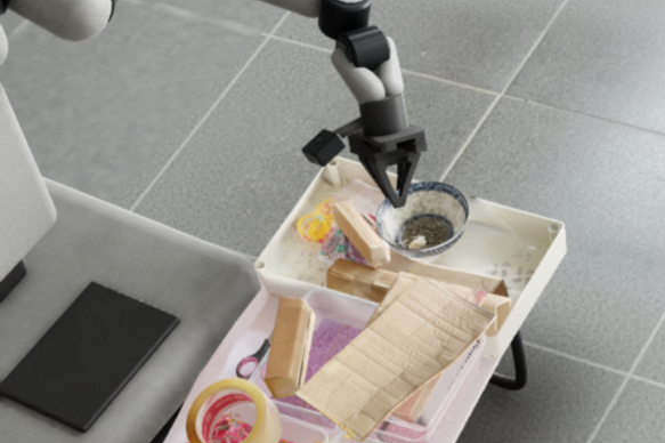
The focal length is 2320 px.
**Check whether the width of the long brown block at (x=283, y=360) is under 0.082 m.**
Yes.

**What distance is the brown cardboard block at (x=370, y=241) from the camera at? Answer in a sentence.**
Seen from the camera, the brown cardboard block at (x=370, y=241) lies at a depth of 2.84 m.

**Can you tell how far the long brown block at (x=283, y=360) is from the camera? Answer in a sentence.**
Measured from the camera, the long brown block at (x=283, y=360) is 2.74 m away.

